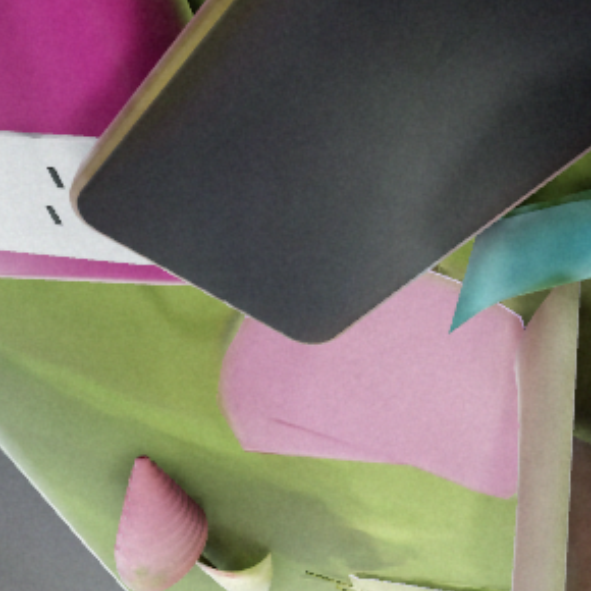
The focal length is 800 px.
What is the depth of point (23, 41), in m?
0.154
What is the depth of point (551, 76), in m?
0.146
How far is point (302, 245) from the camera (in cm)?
17.7
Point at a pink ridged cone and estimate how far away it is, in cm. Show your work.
Position in the image: (143, 557)
Endpoints: (120, 519), (207, 537)
Size in the image = sqrt((207 - 120)^2 + (537 - 519)^2) = 89 px
True size: about 4.2 cm
Distance = focal length * true size / size in the image = 800 * 4.2 / 89 = 37.8 cm
